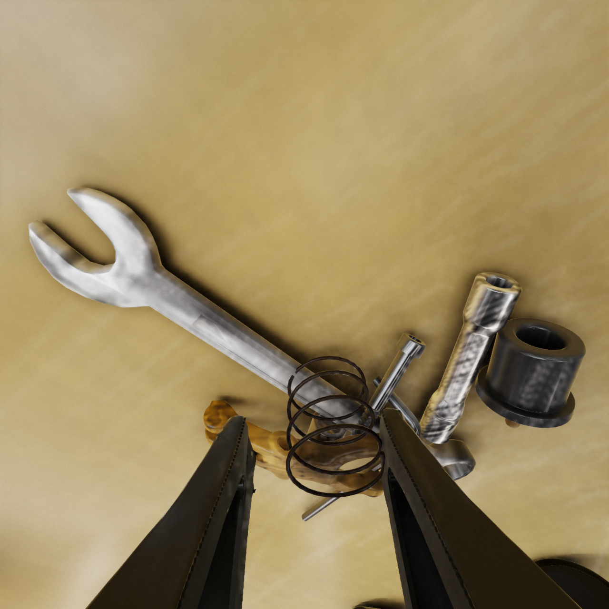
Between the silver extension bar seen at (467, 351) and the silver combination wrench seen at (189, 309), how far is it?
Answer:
About 86mm.
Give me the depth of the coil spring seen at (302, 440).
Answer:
90mm from the camera.
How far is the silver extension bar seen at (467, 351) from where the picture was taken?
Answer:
It's about 112mm away.
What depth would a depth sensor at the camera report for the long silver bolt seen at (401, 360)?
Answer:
Maybe 115mm.
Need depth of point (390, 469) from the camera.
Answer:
Somewhere near 88mm.
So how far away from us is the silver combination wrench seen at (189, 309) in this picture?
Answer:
Its depth is about 104mm.
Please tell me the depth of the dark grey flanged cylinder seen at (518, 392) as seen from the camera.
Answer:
That's 106mm.
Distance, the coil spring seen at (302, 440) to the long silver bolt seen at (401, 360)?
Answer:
Somewhere around 44mm.
